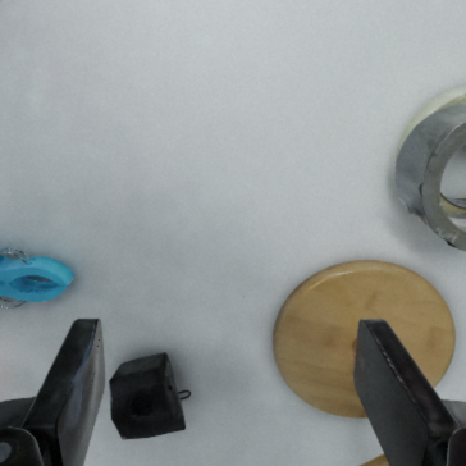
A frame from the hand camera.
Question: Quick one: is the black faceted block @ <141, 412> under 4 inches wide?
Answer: Yes.

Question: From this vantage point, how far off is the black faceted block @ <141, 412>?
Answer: It's 39.3 centimetres away.

